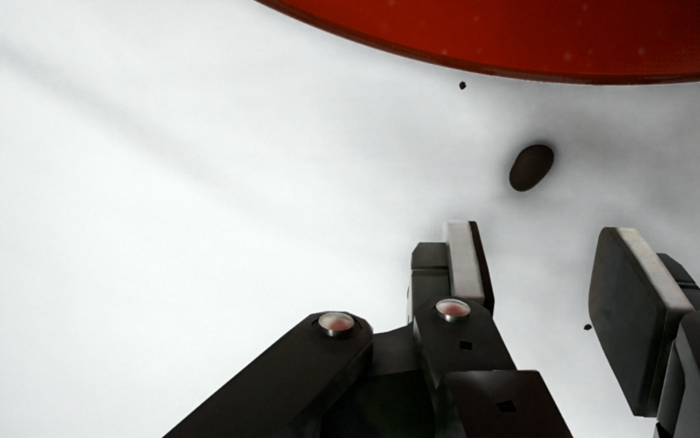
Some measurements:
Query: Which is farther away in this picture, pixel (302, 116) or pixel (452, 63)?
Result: pixel (302, 116)
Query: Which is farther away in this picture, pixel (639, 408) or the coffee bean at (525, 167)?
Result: the coffee bean at (525, 167)
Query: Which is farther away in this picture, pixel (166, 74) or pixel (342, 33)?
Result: pixel (166, 74)
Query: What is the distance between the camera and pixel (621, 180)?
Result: about 18.0 centimeters
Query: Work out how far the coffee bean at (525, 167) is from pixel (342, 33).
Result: about 6.4 centimeters
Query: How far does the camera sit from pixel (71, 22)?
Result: about 16.8 centimeters
